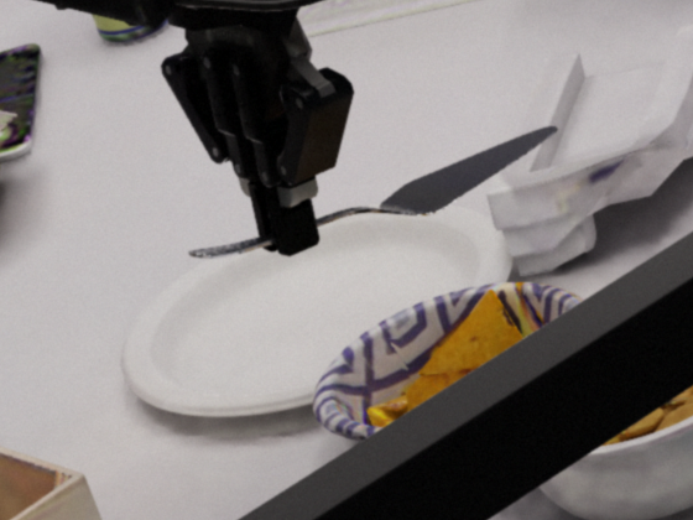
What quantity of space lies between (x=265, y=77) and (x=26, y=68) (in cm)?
75.0

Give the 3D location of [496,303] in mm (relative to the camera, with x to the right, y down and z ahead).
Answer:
(78, 23, 2388)

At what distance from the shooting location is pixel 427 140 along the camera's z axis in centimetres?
267.9

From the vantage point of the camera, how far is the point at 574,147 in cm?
254.7

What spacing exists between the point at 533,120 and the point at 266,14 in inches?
15.73

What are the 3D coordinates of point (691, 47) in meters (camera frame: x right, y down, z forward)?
(0.196, -0.121, 2.601)

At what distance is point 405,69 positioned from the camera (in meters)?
2.777

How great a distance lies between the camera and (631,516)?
2208 millimetres

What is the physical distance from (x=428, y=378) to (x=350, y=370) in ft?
0.139

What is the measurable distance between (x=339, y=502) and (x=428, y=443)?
0.103ft

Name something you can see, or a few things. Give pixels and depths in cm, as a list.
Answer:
- white plastic tray (660, 114): 250.0 cm
- metal utensil (423, 199): 230.1 cm

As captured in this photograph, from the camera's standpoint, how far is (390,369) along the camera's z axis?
239.9 cm

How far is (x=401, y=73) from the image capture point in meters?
2.774

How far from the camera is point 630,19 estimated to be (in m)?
2.743

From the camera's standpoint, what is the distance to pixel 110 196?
2.745 metres
